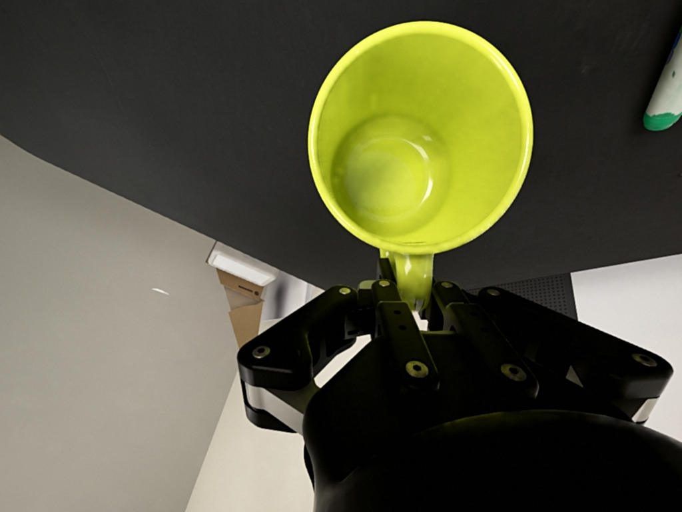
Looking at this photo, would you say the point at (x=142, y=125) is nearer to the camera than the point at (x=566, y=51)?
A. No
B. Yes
A. No
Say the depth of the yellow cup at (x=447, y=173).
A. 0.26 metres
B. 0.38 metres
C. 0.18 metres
C. 0.18 metres
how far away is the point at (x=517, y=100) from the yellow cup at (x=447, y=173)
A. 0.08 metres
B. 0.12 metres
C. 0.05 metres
A. 0.08 metres
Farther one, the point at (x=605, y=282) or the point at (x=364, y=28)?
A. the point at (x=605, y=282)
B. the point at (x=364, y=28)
A. the point at (x=605, y=282)
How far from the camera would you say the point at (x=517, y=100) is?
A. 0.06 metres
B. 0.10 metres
B. 0.10 metres
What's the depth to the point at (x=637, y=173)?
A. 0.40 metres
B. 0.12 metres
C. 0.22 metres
C. 0.22 metres
